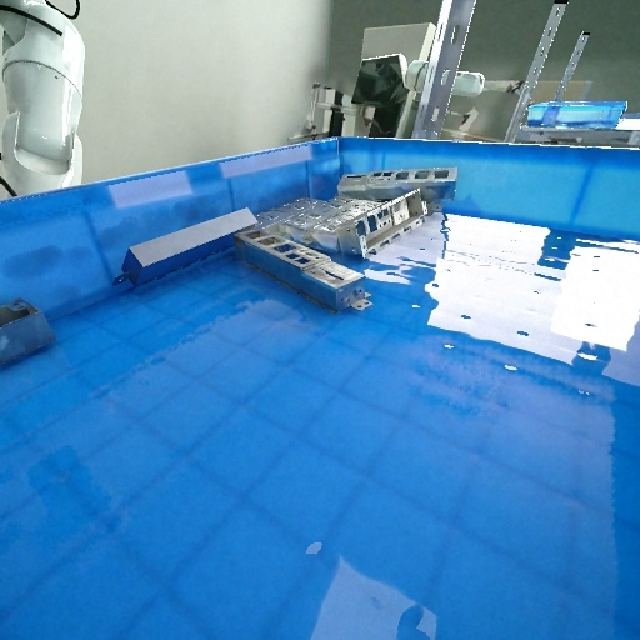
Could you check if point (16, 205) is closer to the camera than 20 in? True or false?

True

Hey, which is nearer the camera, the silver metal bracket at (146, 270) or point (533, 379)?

Point (533, 379)

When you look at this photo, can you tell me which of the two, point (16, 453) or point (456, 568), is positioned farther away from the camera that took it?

Point (16, 453)

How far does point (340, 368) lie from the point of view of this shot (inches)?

About 7.1 in

